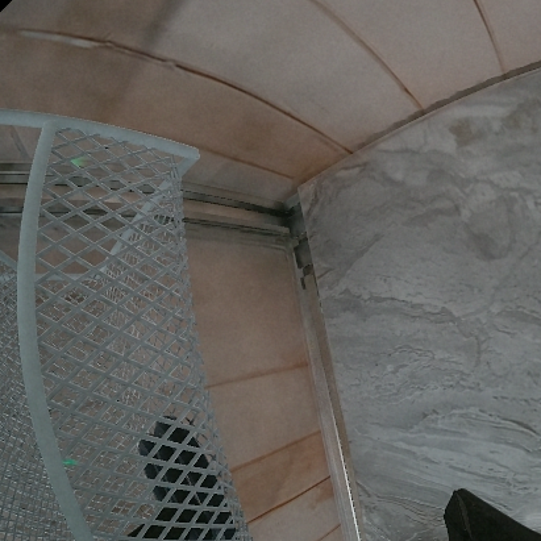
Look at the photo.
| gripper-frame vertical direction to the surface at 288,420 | down |
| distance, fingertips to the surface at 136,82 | 0.21 meters |
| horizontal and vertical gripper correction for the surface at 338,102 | 0.02 meters to the right, 0.18 meters up |
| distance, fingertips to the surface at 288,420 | 0.19 meters |
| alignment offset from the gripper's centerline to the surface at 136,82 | 0.09 meters to the left, 0.17 meters up |
